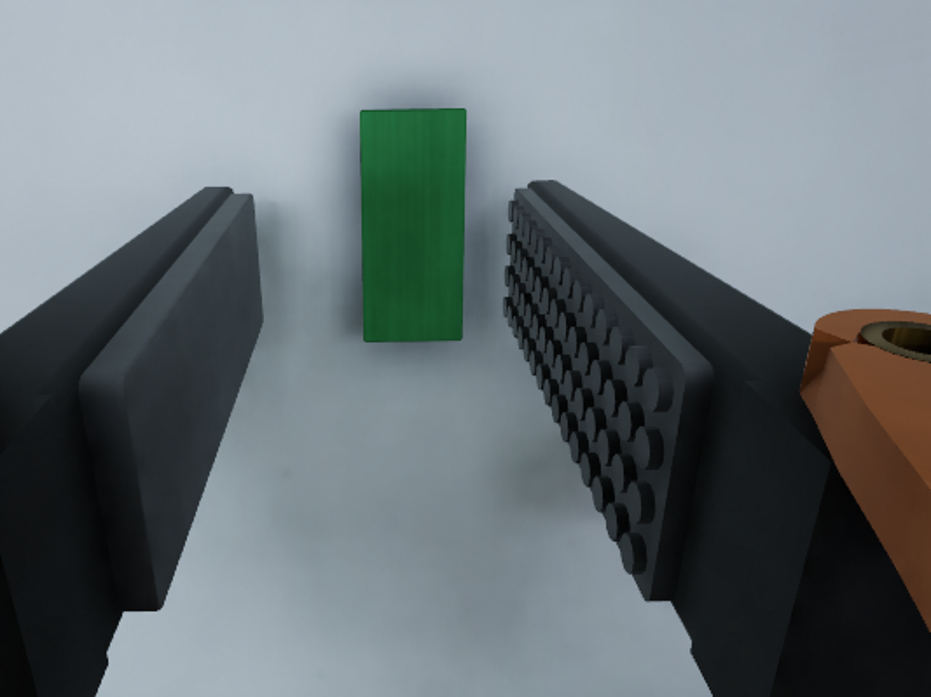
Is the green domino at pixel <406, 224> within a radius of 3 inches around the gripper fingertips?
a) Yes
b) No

a) Yes

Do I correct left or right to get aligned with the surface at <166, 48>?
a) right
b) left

b) left

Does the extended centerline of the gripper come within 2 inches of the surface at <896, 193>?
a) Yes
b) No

b) No

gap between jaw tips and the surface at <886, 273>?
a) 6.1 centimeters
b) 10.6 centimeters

b) 10.6 centimeters

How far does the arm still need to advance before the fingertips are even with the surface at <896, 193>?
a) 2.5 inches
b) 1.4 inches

b) 1.4 inches

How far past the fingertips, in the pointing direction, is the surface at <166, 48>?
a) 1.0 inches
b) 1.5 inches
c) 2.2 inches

b) 1.5 inches

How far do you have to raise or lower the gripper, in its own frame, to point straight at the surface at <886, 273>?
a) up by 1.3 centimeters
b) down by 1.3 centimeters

b) down by 1.3 centimeters

